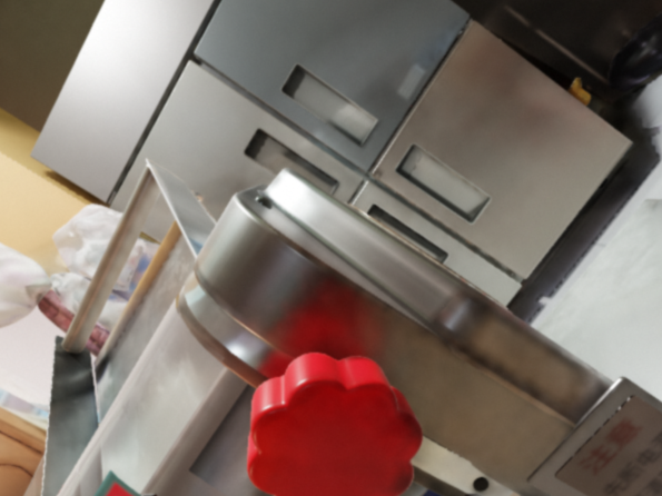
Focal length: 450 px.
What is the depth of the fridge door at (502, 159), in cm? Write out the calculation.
Actual span ≈ 71.8 cm
Edges: (420, 96), (576, 216)
Span in the image = √((576 − 420)² + (216 − 96)²) = 197 px
Depth = focal length × actual span ÷ span in the image = 450 × 71.8 ÷ 197 = 164.0 cm
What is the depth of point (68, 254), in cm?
159.5
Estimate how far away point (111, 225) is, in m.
1.520
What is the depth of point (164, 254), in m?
0.474
